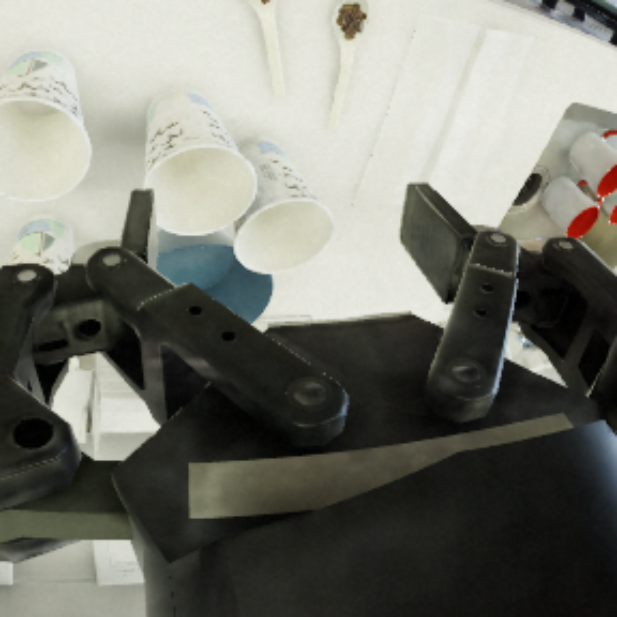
[request] Is the paper cup located at x=206, y=200 at a shallower depth than the white napkin located at x=440, y=86?
1: Yes
2: No
[reply] 1: Yes
[request] Can you see whether the spot at x=457, y=28 or the spot at x=455, y=476 is farther from the camera?
1: the spot at x=457, y=28
2: the spot at x=455, y=476
[reply] 1: the spot at x=457, y=28
[request] What is the depth value of the spot at x=253, y=545?
1: 4.8 cm
2: 9.7 cm
3: 19.4 cm
4: 38.9 cm
[reply] 1: 4.8 cm
[request] Give me the depth of the spot at x=457, y=159.
1: 32.9 cm
2: 112.8 cm
3: 61.0 cm
4: 17.8 cm
[reply] 3: 61.0 cm
